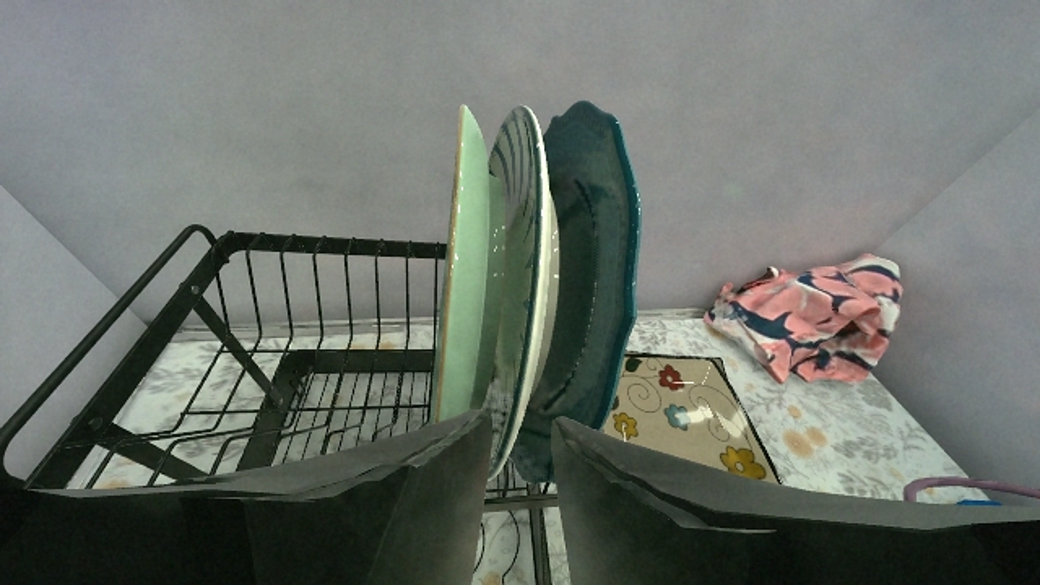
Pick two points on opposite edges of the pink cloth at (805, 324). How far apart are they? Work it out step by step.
Actual span ≈ 18.1 cm
Edges: (799, 273), (813, 381)
Apparent span = sqrt((813 - 799)^2 + (381 - 273)^2) = 109 px
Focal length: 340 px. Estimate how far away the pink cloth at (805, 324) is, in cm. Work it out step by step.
Depth = focal length * actual span / apparent span = 340 * 18.1 / 109 = 56.5 cm
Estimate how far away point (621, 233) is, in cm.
12.1
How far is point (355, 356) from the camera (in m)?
0.424
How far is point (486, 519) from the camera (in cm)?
37.9
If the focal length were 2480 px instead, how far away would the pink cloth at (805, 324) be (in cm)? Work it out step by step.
Depth = focal length * actual span / apparent span = 2480 * 18.1 / 109 = 411.8 cm
